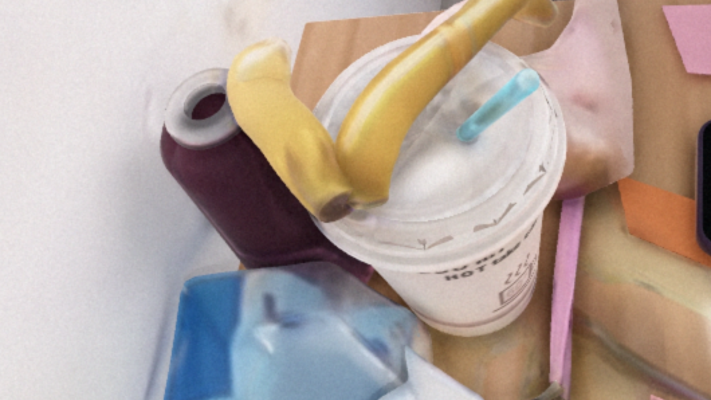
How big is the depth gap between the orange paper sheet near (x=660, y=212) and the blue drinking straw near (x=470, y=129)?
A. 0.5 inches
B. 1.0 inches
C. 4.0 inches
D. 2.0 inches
C. 4.0 inches
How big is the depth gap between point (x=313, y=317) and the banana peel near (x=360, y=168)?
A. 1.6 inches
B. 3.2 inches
B. 3.2 inches
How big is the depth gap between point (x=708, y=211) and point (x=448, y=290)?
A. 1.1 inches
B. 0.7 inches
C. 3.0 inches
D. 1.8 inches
D. 1.8 inches
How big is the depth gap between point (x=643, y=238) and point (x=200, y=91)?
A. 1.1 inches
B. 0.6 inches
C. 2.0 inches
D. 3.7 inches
C. 2.0 inches
